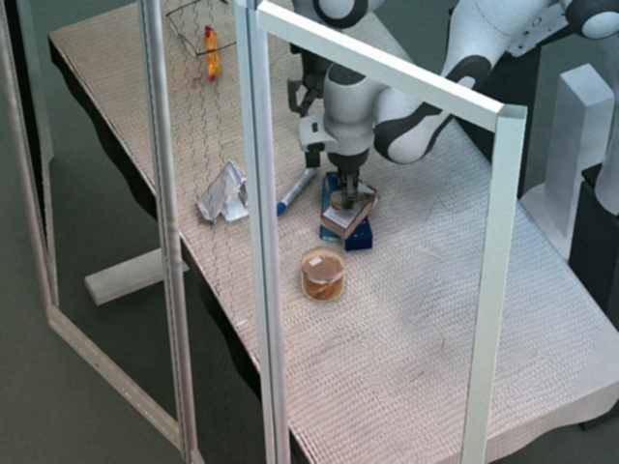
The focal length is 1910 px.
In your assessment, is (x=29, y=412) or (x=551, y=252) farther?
(x=29, y=412)

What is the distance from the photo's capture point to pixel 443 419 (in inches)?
128.94

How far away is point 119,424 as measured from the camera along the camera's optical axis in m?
4.074

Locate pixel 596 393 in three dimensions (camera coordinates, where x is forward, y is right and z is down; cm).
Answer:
(332.3, 50.0, 28.2)

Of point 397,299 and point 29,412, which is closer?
point 397,299

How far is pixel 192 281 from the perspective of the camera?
14.180 ft

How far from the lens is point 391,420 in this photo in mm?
3274

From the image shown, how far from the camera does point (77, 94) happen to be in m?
3.840

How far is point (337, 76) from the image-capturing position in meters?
3.206

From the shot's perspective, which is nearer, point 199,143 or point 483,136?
point 199,143

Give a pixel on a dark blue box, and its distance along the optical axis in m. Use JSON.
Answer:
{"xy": [353, 241], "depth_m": 3.480}

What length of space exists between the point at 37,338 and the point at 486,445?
1324 mm

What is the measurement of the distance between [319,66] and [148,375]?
980 mm

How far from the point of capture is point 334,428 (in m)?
3.263

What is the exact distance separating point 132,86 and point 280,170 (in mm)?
371

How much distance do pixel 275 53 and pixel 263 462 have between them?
0.862 m

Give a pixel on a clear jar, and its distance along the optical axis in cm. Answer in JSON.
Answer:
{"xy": [318, 295], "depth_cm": 342.2}

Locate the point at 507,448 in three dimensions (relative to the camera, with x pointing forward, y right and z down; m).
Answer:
(3.305, 0.343, 0.375)

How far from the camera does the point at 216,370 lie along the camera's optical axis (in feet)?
13.660
